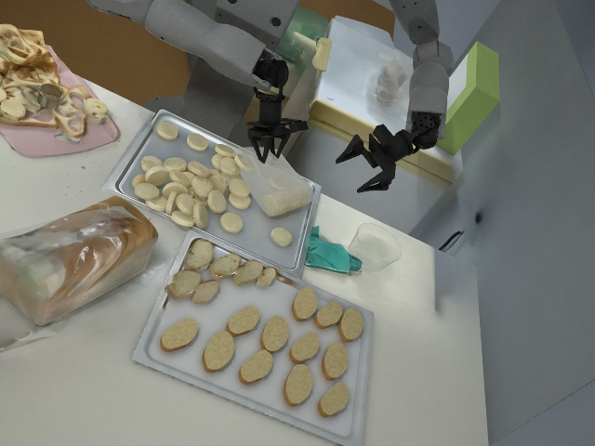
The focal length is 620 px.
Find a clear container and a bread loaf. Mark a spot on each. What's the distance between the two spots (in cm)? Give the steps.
Clear container: at (376, 241), depth ≈ 157.7 cm
Bread loaf: at (99, 238), depth ≈ 107.7 cm
Gap across the image ≈ 54.9 cm
Depth gap = 157.7 - 107.7 = 50.0 cm
Straight-line distance = √(gap across the image² + depth gap²) = √(54.9² + 50.0²) = 74.3 cm
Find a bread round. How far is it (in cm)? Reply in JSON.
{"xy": [14, 113], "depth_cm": 132.1}
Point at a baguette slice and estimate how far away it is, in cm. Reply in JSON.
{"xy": [189, 278], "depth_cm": 124.8}
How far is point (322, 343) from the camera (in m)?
1.309
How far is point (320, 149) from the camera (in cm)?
202.1
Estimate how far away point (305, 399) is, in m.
1.199
